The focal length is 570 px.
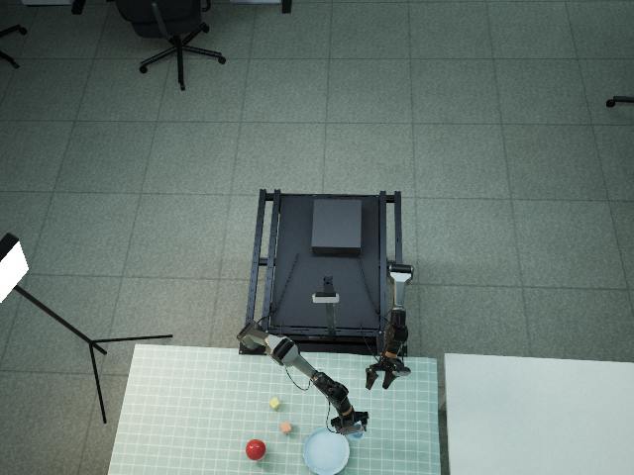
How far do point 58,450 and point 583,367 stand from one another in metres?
2.640

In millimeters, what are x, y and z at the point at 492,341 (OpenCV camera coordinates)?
(986, 586, 3183)

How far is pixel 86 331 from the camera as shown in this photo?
3.329m

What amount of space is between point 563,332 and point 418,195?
1181 millimetres

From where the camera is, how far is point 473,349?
10.394ft

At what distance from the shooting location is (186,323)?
3.322m

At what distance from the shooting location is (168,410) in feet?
7.728

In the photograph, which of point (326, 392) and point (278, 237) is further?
point (278, 237)

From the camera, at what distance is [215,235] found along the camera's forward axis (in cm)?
358.4

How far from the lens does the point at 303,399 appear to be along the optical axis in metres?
2.350

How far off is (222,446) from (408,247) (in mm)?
1711

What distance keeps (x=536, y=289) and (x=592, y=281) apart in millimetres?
336

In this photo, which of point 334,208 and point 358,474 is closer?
point 358,474

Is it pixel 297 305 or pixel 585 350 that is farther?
pixel 585 350

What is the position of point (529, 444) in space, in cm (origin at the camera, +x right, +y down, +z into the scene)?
(83.6, 81.6, 223.2)

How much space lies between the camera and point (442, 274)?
338.5 centimetres

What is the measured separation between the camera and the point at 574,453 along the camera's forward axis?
221.0cm
